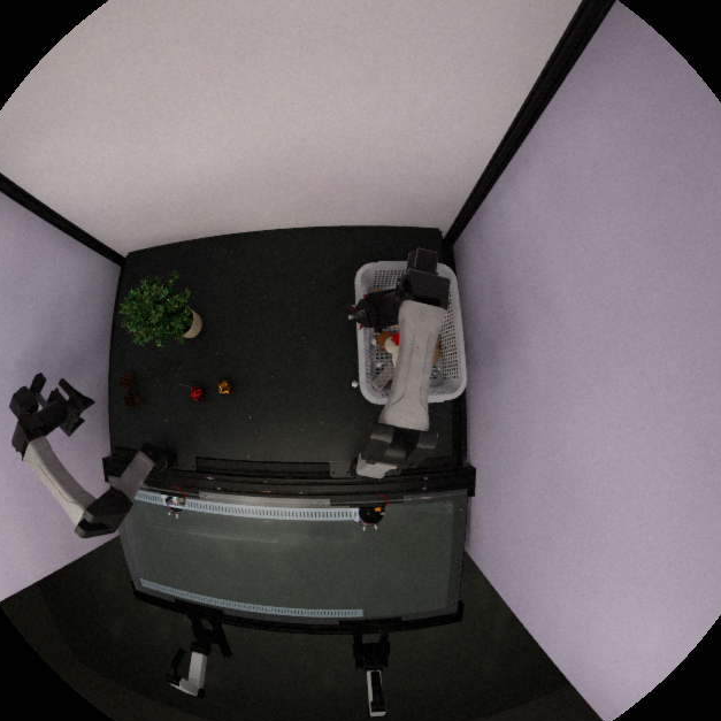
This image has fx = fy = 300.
Q1. How far does the camera sit from the surface at <139, 267>? [cm]
A1. approximately 84.0 cm

Q2. Determine the distance from the surface at <150, 311> to the surface at <139, 267>. [cm]
A2. approximately 46.2 cm

Q3. How far back from the lens is the light grey plastic basket @ <450, 388>? [cm]
A3. approximately 77.0 cm

Q4. What's the distance between the surface at <349, 389> and the light grey plastic basket @ <450, 388>? [cm]
A4. approximately 27.2 cm

Q5. What is the distance between the surface at <511, 124> and the surface at <217, 470>, measured point to point? [cm]
A5. approximately 114.4 cm

Q6. Measure the straight-line distance from the surface at <181, 352> to the surface at <108, 401>. [cm]
A6. approximately 39.8 cm

Q7. whats closer to the camera the surface at <150, 311> or the surface at <217, 470>
A7. the surface at <150, 311>

Q8. How far off is the surface at <181, 352> from whoever took this picture? [cm]
A8. approximately 81.7 cm

